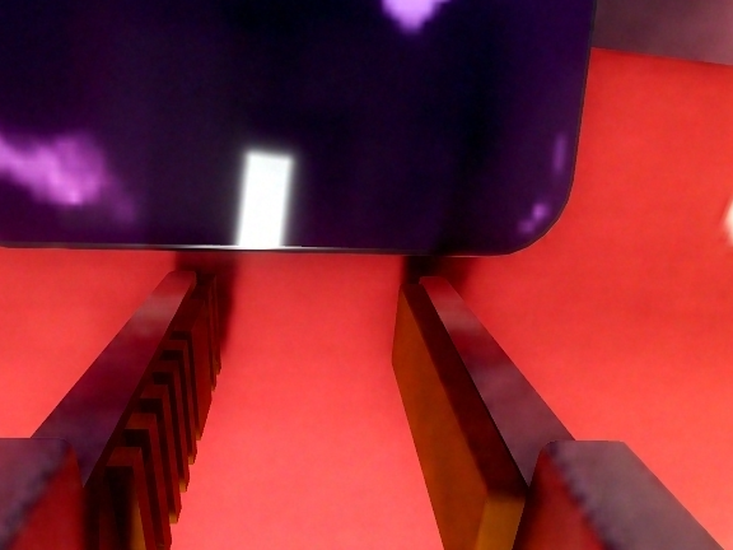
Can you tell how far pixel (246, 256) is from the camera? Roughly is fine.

It's about 7 centimetres away.

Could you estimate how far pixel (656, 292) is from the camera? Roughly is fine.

The camera is 8 centimetres from pixel (656, 292).

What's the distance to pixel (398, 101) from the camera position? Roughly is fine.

Around 6 centimetres.

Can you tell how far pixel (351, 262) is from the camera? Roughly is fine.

About 7 centimetres.

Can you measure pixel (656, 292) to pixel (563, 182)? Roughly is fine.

About 3 centimetres, straight-line.

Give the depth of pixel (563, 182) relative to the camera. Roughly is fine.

About 6 centimetres.

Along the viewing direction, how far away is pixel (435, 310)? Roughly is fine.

I'd say 6 centimetres.

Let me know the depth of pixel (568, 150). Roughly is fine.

Looks like 6 centimetres.

